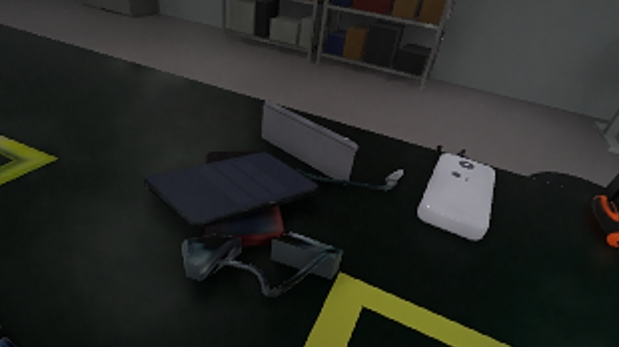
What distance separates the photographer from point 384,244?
379 mm

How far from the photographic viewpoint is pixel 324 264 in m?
0.317

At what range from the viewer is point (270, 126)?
516 millimetres

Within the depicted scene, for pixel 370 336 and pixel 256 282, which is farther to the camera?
pixel 256 282

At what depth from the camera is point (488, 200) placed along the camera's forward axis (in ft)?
1.404

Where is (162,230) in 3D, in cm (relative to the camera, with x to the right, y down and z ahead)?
(-15.1, 5.8, 35.2)

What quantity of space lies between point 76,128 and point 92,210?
19.8 centimetres

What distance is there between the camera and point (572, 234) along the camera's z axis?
43.8cm

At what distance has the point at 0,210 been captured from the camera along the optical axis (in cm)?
34.4

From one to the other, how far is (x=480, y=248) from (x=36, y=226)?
462 mm

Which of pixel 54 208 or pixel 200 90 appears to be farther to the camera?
pixel 200 90

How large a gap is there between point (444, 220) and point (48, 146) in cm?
50.4

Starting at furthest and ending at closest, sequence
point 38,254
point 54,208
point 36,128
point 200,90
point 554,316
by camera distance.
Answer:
1. point 200,90
2. point 36,128
3. point 54,208
4. point 554,316
5. point 38,254

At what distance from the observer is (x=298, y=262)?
32.6 cm

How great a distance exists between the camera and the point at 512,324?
0.316m

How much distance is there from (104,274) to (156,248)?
4.8cm

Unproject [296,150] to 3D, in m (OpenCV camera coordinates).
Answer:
(-0.020, -0.032, 0.497)

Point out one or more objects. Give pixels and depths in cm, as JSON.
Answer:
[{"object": "white rounded box", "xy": [464, 206], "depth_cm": 41.0}, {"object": "blue-grey phone", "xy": [246, 192], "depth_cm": 38.5}]
